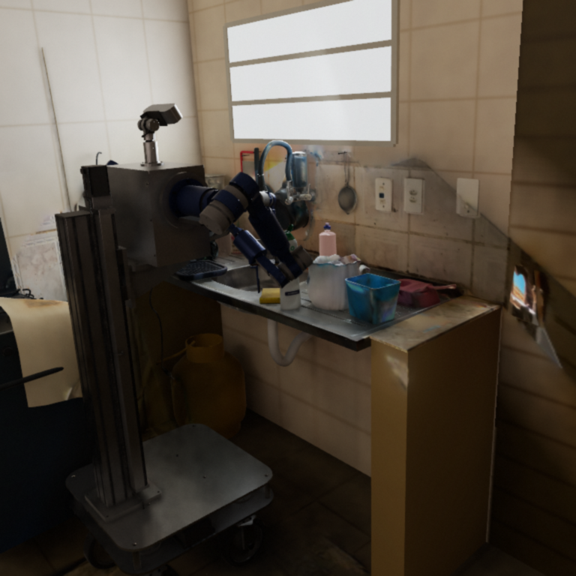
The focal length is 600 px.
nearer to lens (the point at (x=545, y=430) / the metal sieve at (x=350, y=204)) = the point at (x=545, y=430)
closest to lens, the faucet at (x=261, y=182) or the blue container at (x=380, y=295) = the blue container
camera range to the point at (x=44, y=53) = 238 cm
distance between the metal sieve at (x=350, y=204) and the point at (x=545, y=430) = 103 cm
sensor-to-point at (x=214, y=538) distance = 222 cm
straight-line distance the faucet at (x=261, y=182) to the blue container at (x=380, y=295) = 70 cm
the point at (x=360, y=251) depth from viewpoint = 230 cm
